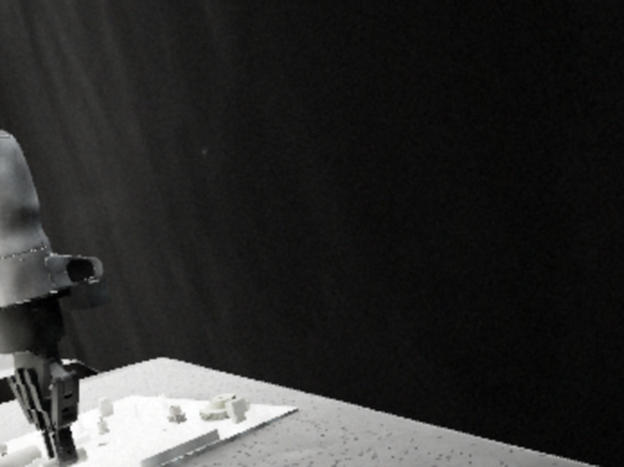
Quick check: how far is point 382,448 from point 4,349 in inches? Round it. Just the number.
15
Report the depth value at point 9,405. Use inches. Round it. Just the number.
60
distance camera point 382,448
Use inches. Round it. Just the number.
34
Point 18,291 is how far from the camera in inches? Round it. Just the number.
34
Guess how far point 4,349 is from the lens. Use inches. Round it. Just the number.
34
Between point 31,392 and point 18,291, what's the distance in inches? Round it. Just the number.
5
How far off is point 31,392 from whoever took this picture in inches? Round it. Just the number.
36
